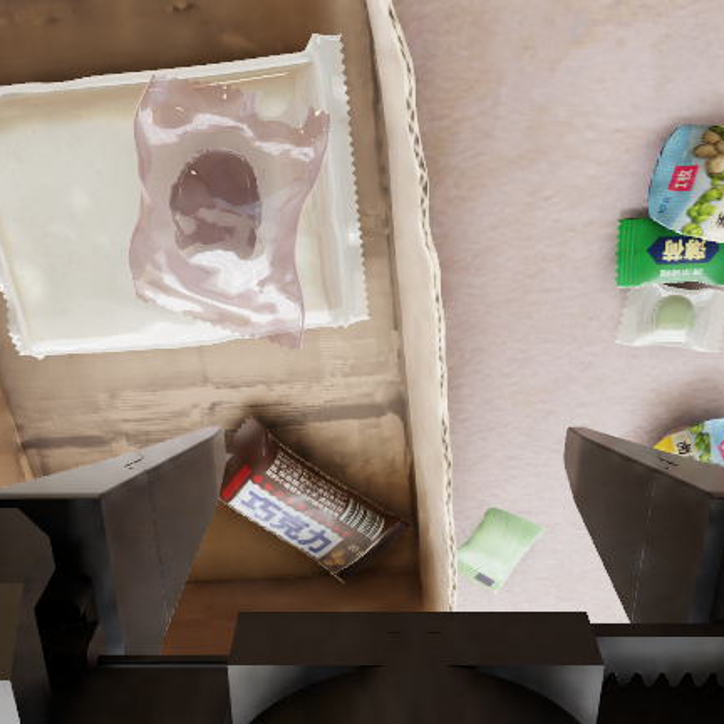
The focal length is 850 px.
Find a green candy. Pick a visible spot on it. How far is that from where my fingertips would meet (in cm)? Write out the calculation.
Where the fingertips would meet: at (395, 440), depth ≈ 21.5 cm
Green candy: at (666, 325), depth ≈ 31.2 cm
Ahead = object depth − fingertip depth = 31.2 − 21.5 = 9.7 cm
Right of the fingertips ≈ 10.2 cm
Down from the fingertips ≈ -3.3 cm
Total distance = √(ahead² + right² + down²) = √(9.7² + 10.2² + (-3.3)²) = 14.5 cm
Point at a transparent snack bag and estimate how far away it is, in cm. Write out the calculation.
Pixel: (230, 238)
Opposite edges: (205, 323), (236, 88)
Apparent size = √((236 − 205)² + (323 − 88)²) = 237 px
Real size ≈ 7.4 cm
Distance = focal length × real size / apparent size = 850 × 7.4 / 237 = 26.5 cm
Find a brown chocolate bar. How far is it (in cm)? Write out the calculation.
Pixel: (258, 480)
Opposite edges: (281, 538), (325, 474)
Apparent size = √((325 − 281)² + (538 − 474)²) = 78 px
Real size ≈ 3.2 cm
Distance = focal length × real size / apparent size = 850 × 3.2 / 78 = 34.9 cm
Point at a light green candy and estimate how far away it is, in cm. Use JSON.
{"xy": [488, 553], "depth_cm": 36.8}
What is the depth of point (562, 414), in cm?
34.3
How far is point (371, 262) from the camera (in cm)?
30.7
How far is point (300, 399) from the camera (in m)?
0.333
